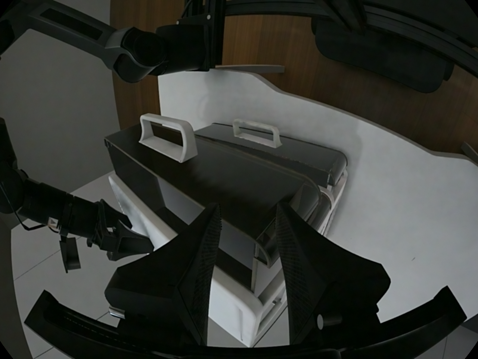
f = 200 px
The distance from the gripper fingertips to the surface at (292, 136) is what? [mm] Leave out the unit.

292

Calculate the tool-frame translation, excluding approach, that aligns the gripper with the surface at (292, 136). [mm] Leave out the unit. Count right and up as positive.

(94, -18)

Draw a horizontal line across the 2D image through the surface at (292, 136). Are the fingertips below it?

yes

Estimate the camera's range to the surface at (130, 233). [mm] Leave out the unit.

230

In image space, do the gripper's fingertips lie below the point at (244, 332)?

no

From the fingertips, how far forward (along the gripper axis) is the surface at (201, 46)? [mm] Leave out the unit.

285

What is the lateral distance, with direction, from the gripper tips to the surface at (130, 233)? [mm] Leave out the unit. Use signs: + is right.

-150

